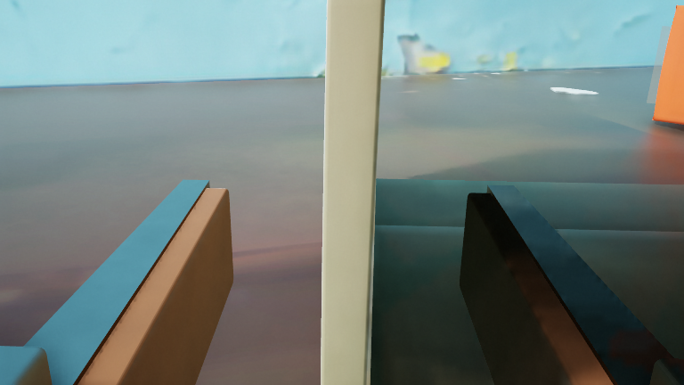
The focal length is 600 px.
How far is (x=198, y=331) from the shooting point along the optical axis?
67 millimetres

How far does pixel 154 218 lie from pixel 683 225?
18.1 cm

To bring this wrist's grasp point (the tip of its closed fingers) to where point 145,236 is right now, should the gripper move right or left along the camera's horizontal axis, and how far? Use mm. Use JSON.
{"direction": "left", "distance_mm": 23}

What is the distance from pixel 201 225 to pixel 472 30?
18.05 inches

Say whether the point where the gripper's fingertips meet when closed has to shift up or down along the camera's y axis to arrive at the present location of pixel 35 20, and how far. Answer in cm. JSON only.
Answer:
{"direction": "up", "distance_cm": 12.4}

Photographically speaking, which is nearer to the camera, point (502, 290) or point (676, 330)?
point (502, 290)

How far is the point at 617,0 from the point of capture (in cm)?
51.5

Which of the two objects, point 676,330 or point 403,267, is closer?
point 676,330

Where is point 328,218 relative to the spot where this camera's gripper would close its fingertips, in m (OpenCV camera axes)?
(-0.001, -0.005, -0.057)

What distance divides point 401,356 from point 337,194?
10.4 centimetres

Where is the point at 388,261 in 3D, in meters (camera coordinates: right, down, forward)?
(0.013, 0.019, 0.167)

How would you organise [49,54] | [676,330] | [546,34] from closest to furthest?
[676,330]
[49,54]
[546,34]

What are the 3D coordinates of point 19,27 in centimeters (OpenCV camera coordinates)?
(-22.0, -11.3, 40.6)

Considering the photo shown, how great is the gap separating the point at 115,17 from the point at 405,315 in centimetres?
36.2

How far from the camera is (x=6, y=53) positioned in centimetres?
41.0

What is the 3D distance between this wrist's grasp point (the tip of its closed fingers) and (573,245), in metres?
0.115

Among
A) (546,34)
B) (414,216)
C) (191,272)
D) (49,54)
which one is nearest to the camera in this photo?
(191,272)

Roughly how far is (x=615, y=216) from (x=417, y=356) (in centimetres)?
10.9

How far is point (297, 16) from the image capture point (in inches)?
17.75

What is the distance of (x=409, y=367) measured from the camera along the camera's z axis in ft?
0.402

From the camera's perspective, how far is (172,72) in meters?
0.442

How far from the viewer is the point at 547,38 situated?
0.510 meters

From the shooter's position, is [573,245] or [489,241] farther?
[573,245]

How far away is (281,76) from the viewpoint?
1.520 feet

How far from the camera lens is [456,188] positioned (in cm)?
22.2

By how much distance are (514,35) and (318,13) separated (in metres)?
0.170

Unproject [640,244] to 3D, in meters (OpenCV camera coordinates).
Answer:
(0.090, 0.016, 0.180)
